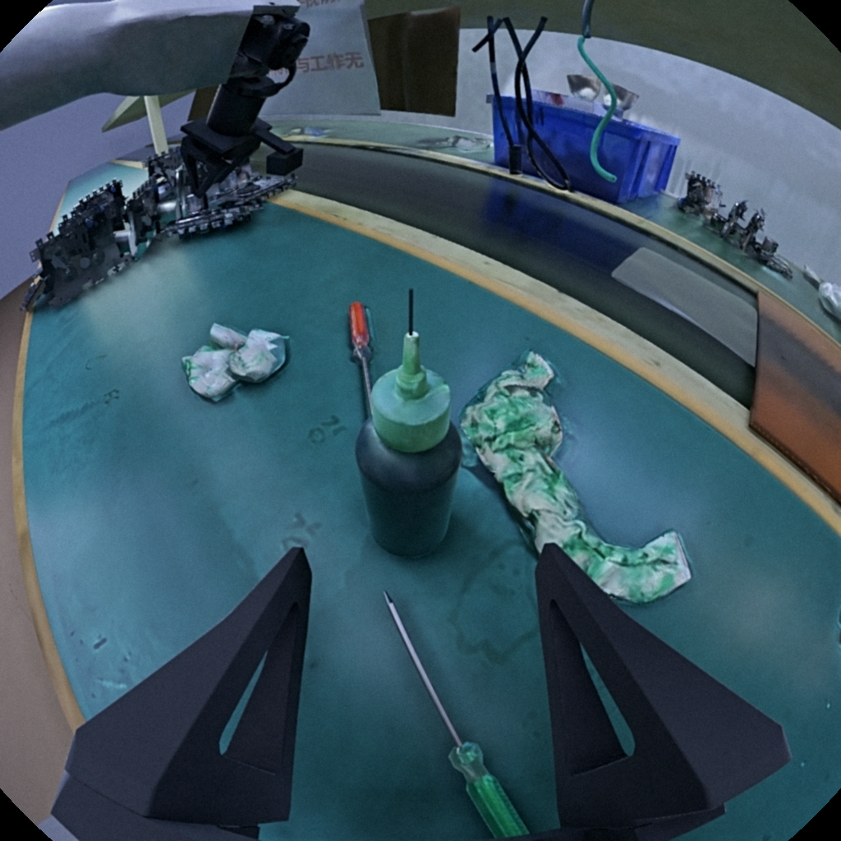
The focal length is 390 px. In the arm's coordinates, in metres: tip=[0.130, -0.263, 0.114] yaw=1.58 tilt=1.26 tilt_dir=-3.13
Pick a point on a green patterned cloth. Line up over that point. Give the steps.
Green patterned cloth: at (524, 477)
Going straight down, the gripper lands at: (419, 605)
Offset right in the image ~ 0.047 m
Offset up in the image ~ 0.055 m
Image right, in the arm's axes = (cos(yaw), sin(yaw)) = (cos(1.58), sin(1.58)) = (-0.009, 1.000)
Image up, in the arm's axes = (-sin(yaw), cos(yaw)) = (-1.000, -0.009)
Move = offset right * image right + offset up * image up = 0.047 * (-0.009, 1.000) + 0.055 * (-1.000, -0.009) = (-0.055, 0.047) m
New position = tip + move = (0.130, -0.263) + (-0.055, 0.047) = (0.075, -0.216) m
Length of the move = sqrt((-0.055)**2 + 0.047**2) = 0.072 m
Lined up before moving (within 0.02 m)? 0.072 >= 0.02, so no
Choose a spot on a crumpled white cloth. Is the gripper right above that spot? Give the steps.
Crumpled white cloth: at (208, 365)
Going straight down, the gripper lands at: (419, 605)
Offset right in the image ~ -0.137 m
Offset up in the image ~ 0.132 m
Image right, in the arm's axes = (cos(yaw), sin(yaw)) = (cos(1.58), sin(1.58)) = (-0.009, 1.000)
Image up, in the arm's axes = (-sin(yaw), cos(yaw)) = (-1.000, -0.009)
Move = offset right * image right + offset up * image up = -0.137 * (-0.009, 1.000) + 0.132 * (-1.000, -0.009) = (-0.131, -0.138) m
New position = tip + move = (0.130, -0.263) + (-0.131, -0.138) = (-0.001, -0.401) m
Length of the move = sqrt((-0.131)**2 + (-0.138)**2) = 0.190 m
Lined up (within 0.02 m)? 0.190 >= 0.02, so no
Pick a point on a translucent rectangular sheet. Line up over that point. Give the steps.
Translucent rectangular sheet: at (645, 272)
Going straight down, the gripper lands at: (419, 605)
Offset right in the image ~ 0.249 m
Offset up in the image ~ 0.320 m
Image right, in the arm's axes = (cos(yaw), sin(yaw)) = (cos(1.58), sin(1.58)) = (-0.009, 1.000)
Image up, in the arm's axes = (-sin(yaw), cos(yaw)) = (-1.000, -0.009)
Move = offset right * image right + offset up * image up = 0.249 * (-0.009, 1.000) + 0.320 * (-1.000, -0.009) = (-0.322, 0.246) m
New position = tip + move = (0.130, -0.263) + (-0.322, 0.246) = (-0.192, -0.017) m
Length of the move = sqrt((-0.322)**2 + 0.246**2) = 0.405 m
Lined up before moving (within 0.02 m)? 0.405 >= 0.02, so no
